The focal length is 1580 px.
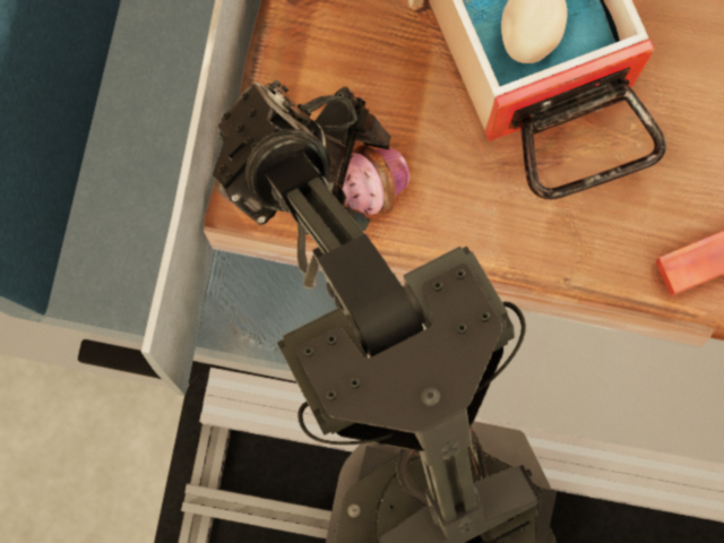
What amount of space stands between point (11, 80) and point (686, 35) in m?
0.51

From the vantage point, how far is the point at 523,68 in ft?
3.64

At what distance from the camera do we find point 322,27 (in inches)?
45.82

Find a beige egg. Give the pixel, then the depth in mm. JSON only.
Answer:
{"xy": [539, 37], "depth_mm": 1083}

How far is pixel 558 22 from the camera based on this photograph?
1.09 m

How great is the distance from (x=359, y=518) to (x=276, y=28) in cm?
36.3

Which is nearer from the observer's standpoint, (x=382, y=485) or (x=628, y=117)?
(x=382, y=485)

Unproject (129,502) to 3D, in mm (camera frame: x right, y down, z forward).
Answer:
(-260, 259, 1773)

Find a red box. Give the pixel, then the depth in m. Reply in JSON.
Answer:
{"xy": [692, 265], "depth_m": 1.117}

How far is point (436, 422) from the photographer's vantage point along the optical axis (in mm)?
713

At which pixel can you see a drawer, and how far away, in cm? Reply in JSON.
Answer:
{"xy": [516, 108], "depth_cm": 107.9}

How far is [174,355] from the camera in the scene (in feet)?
3.82

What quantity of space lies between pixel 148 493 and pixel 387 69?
0.78 m

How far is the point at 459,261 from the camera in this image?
2.440 ft

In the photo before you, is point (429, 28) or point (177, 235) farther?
point (429, 28)

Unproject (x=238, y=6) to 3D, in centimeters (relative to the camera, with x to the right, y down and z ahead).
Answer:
(-9.0, -19.2, 114.5)

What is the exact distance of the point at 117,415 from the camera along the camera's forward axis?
70.47 inches

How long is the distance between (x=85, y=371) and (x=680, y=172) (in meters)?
0.87

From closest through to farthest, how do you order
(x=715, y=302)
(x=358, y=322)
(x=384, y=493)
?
(x=358, y=322), (x=384, y=493), (x=715, y=302)

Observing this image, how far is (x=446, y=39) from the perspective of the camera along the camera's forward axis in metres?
1.16
